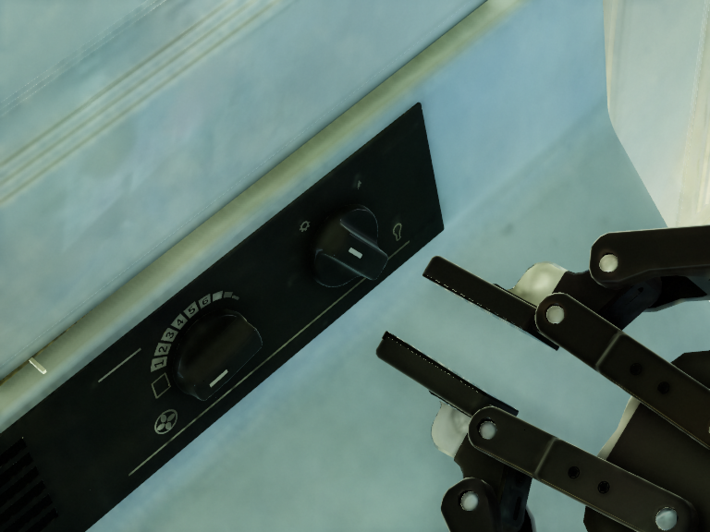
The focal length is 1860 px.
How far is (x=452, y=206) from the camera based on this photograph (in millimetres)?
561

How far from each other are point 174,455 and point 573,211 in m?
0.155

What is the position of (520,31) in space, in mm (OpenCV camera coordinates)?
(49, -69, 547)

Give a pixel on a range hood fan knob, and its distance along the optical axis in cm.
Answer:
[203,359], 49.8 cm

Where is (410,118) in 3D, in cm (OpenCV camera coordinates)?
(1.6, -4.2, 52.6)

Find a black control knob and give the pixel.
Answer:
[337, 255]

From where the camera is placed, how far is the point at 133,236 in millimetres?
466

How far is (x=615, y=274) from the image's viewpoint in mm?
466

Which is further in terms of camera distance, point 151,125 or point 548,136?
point 548,136

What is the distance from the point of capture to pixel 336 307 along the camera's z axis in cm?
54.0

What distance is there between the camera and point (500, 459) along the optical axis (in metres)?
0.467

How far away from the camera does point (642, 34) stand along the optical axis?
0.622 meters

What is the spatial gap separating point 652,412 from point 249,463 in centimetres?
13.1

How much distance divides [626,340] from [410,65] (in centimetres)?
11.7

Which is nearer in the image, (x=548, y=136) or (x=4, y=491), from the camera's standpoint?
(x=4, y=491)

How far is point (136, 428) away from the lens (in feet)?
1.638

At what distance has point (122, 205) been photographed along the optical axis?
1.491ft

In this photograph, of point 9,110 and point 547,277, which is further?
point 547,277

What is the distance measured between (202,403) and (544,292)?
0.102m
